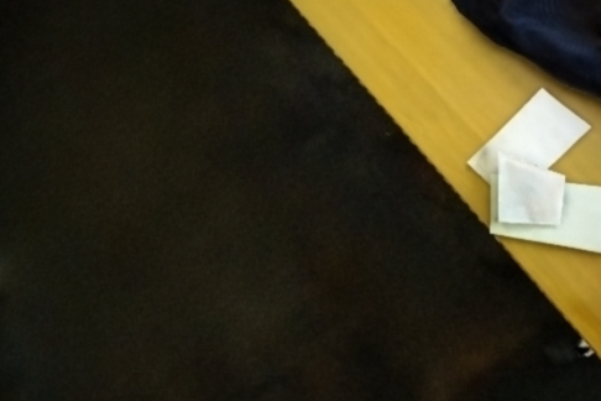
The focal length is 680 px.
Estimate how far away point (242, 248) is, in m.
2.174
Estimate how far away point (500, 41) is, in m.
1.295
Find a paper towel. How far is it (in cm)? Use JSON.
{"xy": [544, 193], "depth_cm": 117.1}
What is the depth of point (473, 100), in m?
1.297
